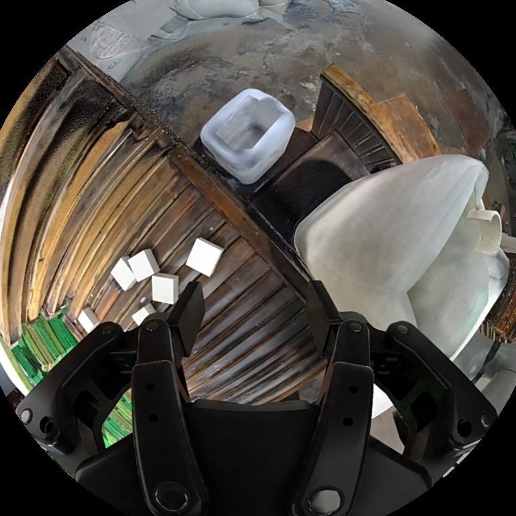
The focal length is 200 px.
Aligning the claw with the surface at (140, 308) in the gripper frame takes 10 inches left and 7 inches down.
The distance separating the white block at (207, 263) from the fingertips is 9 inches.
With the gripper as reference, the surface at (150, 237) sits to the left.
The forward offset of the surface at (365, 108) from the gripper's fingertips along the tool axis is 11 inches.
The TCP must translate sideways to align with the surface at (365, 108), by 9 inches right.
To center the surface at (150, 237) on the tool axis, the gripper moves 8 inches left and 1 inch down.
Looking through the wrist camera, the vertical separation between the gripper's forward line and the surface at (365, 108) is 10 inches up.
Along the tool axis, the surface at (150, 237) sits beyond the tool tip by 9 inches.
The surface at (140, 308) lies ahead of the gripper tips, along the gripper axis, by 8 inches.
